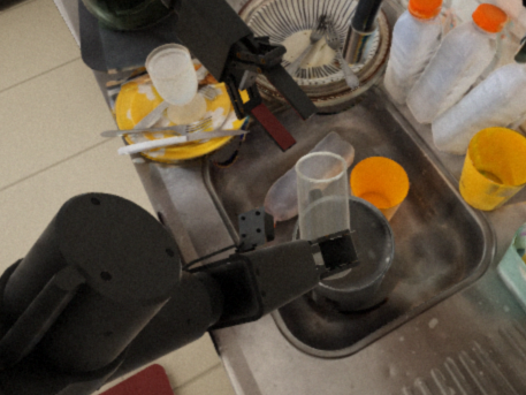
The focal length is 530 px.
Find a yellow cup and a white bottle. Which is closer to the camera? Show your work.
Yellow cup: pixel (486, 173), depth ~ 81.6 cm
White bottle: pixel (483, 101), depth ~ 73.5 cm
Compare the depths: 73.5 < 81.6
Closer to the camera: white bottle
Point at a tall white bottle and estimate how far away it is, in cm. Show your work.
Position in the image: (462, 48)
Opposite edges: (432, 57), (469, 87)
Apparent size = sqrt((469 - 432)**2 + (87 - 57)**2) = 48 px
Physical size ~ 7.1 cm
Depth = focal length * physical size / apparent size = 530 * 7.1 / 48 = 78.4 cm
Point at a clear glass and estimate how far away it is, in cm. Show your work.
Position in the image: (328, 192)
Opposite edges: (298, 197), (348, 194)
Apparent size = sqrt((348 - 298)**2 + (197 - 194)**2) = 50 px
Physical size ~ 5.5 cm
Depth = focal length * physical size / apparent size = 530 * 5.5 / 50 = 58.3 cm
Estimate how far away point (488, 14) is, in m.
0.715
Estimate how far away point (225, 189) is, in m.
0.960
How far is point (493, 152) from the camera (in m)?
0.783
